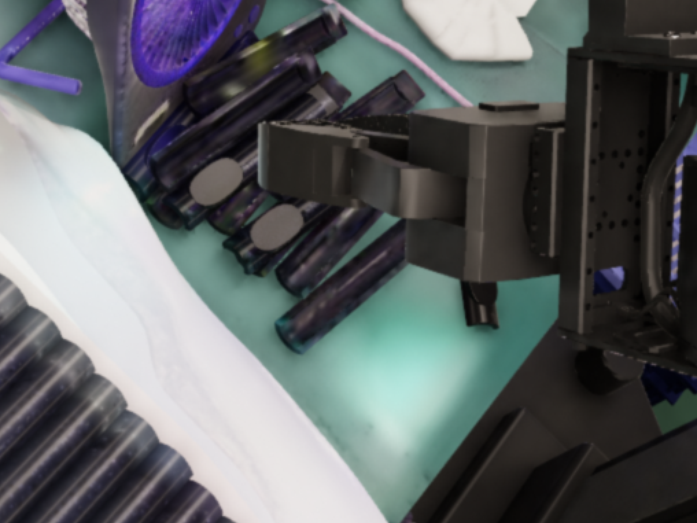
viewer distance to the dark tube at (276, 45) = 829 millimeters
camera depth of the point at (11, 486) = 661 millimeters
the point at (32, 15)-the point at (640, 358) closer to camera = The point at (640, 358)
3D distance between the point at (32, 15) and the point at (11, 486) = 261 millimeters
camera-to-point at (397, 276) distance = 825 millimeters
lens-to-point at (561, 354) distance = 1466 millimeters
